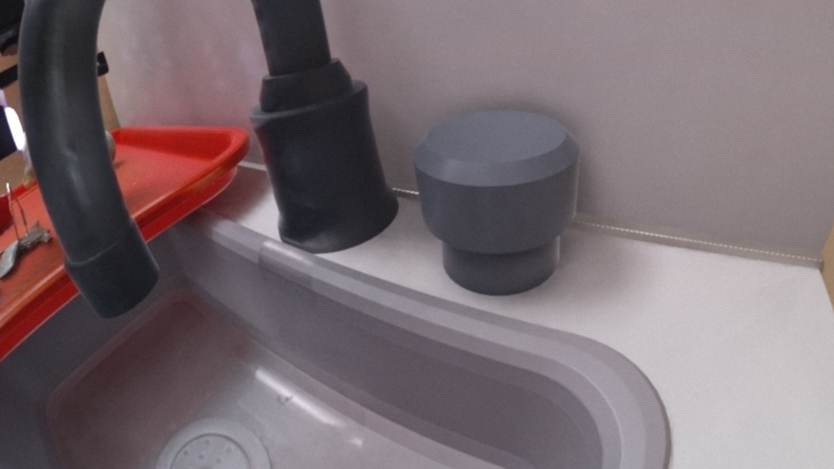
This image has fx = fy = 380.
> Edge to edge, how wide is the tap knob?
1. 0.069 meters
2. 0.027 meters
3. 0.043 meters
3. 0.043 meters
> Distance from camera: which is greater, the tap knob or the silver metallic trinket near (30, 236)?
1. the tap knob
2. the silver metallic trinket
2. the silver metallic trinket
